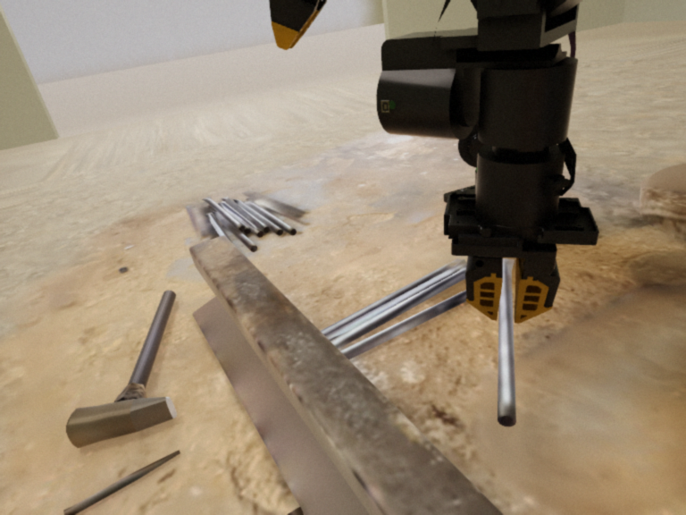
(1) Compared with the rusty steel beam seen at (x=284, y=355), is the dark handled steel hammer seen at (x=103, y=421) farther from the camera? Write 1 for yes and 0 for no.
Solution: 1
(2) closer to camera: the spot at (x=292, y=465) or the spot at (x=414, y=500)? Reply in plain English.
Solution: Of the spot at (x=292, y=465) and the spot at (x=414, y=500), the camera is closer to the spot at (x=414, y=500).
(3) What's the depth to the thin steel punch seen at (x=150, y=468)? Measure in millimeters. Reply in plain English.
Solution: The thin steel punch seen at (x=150, y=468) sits 360 mm from the camera.
(4) Do you think the spot at (x=302, y=476) or the spot at (x=100, y=434) is closer to the camera? Reply in plain English.
Solution: Comparing how far the spot at (x=302, y=476) and the spot at (x=100, y=434) are from the camera, the nearer is the spot at (x=302, y=476).
(5) What depth would a depth sensor at the camera report for the spot at (x=467, y=211)? Measure in millimeters. Reply in plain English.
Solution: From where the picture was taken, the spot at (x=467, y=211) is about 345 mm away.
(6) From the viewpoint of this shot, is the spot at (x=514, y=157) under 200 mm away? Write 1 for yes and 0 for no.
Solution: 0
(7) From the rusty steel beam seen at (x=284, y=355), how far is the dark handled steel hammer seen at (x=103, y=421)? Measure in millimeters. Reply in plain English.
Solution: The dark handled steel hammer seen at (x=103, y=421) lies at a distance from the rusty steel beam seen at (x=284, y=355) of about 185 mm.
